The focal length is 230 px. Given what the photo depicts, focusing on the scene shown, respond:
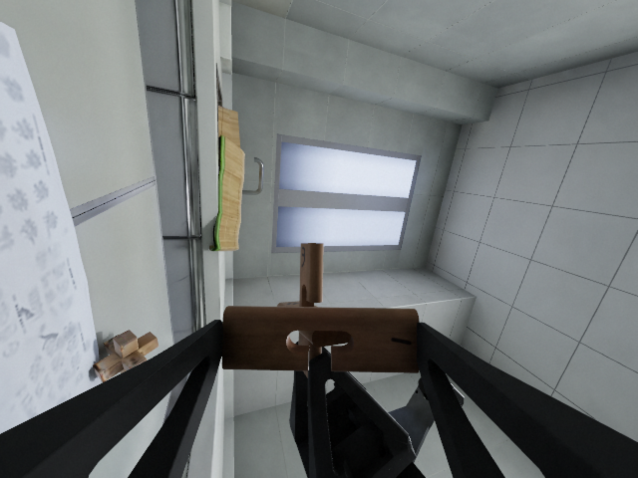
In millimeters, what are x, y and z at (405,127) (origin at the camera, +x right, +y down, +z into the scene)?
(568, -733, 1531)

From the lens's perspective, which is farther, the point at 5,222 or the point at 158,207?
the point at 158,207

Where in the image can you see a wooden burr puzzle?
(131, 354)

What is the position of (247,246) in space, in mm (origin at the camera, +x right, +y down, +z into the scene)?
(-438, 46, 1428)

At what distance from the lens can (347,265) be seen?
67.76 inches

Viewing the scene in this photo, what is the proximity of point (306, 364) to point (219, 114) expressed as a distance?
1.051 m

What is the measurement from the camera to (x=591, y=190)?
3.510ft

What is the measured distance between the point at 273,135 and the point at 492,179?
4.537ft

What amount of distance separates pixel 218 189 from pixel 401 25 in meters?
0.985

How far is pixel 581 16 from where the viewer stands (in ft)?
2.602

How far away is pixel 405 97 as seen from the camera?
4.140ft

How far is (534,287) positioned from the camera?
1.273 meters

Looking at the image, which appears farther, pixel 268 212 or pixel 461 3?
pixel 268 212

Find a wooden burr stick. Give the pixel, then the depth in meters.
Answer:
[241, 346], 0.106 meters

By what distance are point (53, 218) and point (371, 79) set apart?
4.387 ft

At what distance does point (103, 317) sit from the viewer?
0.323m

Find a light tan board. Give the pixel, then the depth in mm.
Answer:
(229, 206), 822 mm

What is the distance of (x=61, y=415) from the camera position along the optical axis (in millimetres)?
49

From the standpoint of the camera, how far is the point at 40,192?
21.7 cm

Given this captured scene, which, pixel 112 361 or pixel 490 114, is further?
pixel 490 114
